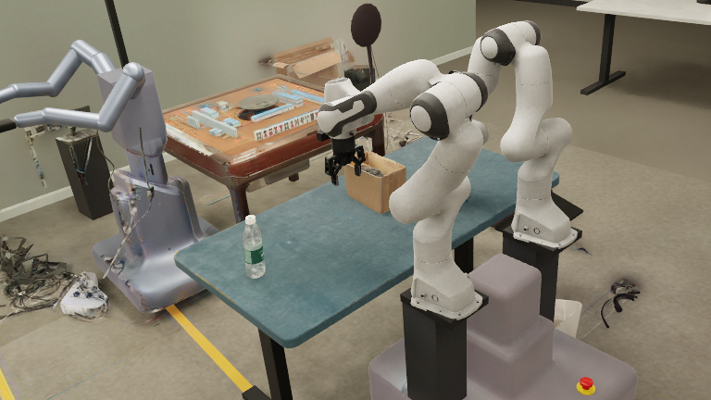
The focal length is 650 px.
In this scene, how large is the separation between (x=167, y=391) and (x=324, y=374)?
2.237 feet

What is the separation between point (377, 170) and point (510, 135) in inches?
25.47

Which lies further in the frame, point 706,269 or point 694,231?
point 694,231

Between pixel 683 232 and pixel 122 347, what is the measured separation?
2976 millimetres

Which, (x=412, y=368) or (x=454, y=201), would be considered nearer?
(x=454, y=201)

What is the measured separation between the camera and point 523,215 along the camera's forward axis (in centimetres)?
220.0

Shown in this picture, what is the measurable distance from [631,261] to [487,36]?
74.26 inches

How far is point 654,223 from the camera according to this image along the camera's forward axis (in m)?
3.674

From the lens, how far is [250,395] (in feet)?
8.905

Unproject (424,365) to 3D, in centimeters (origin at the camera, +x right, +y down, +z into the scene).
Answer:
(21.8, 52.3, 207.1)

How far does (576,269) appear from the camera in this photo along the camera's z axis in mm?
3350

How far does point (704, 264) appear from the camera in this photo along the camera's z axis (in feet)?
10.825

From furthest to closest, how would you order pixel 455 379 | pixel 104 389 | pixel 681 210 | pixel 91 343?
pixel 681 210, pixel 91 343, pixel 104 389, pixel 455 379

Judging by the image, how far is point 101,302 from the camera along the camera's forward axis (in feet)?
10.979

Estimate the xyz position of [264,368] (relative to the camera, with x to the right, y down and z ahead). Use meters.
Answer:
(-0.404, 0.744, 2.899)

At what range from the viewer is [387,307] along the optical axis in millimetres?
3204

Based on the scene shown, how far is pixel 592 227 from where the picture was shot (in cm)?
369.5
